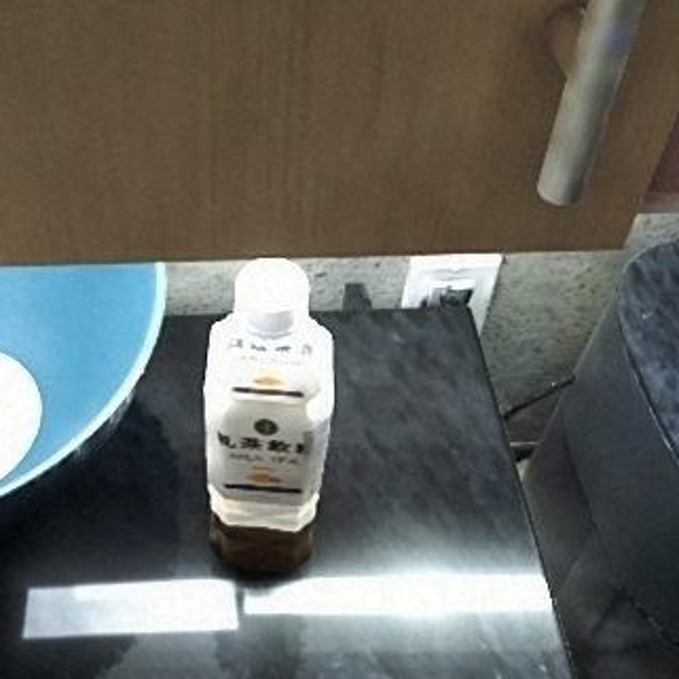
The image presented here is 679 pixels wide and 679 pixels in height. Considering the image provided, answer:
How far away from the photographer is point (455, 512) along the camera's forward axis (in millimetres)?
610

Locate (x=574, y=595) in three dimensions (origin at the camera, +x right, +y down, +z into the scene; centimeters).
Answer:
(17.4, 19.0, 80.1)

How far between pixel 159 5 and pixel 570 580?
671mm

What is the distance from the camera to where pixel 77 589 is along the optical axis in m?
0.556

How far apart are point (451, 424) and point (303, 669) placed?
0.185 m

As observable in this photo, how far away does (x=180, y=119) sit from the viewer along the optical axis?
0.258 m

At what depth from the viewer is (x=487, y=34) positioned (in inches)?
9.79

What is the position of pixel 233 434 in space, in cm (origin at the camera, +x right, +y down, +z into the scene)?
(-5.1, 4.3, 45.8)

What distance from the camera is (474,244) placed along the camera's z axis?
31.1cm

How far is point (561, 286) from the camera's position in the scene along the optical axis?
0.805 m

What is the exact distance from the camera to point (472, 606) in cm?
57.5

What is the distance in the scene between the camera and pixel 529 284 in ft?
2.620

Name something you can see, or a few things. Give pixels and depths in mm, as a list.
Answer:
- bottle (273, 527): 530 mm
